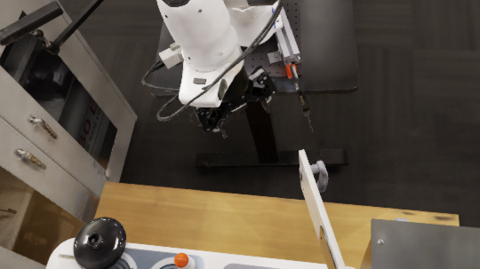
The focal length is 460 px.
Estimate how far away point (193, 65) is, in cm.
68.7
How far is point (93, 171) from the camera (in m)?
1.809
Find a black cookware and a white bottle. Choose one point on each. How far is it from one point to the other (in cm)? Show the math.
Black cookware: pixel (100, 244), depth ~ 99.0 cm
White bottle: pixel (183, 259), depth ~ 91.7 cm
Gap in the image plane ~ 18.9 cm
Depth gap = 99.0 - 91.7 = 7.3 cm
Straight-line distance = sqrt(gap in the image plane**2 + depth gap**2) = sqrt(18.9**2 + 7.3**2) = 20.3 cm
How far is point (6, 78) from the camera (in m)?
1.306
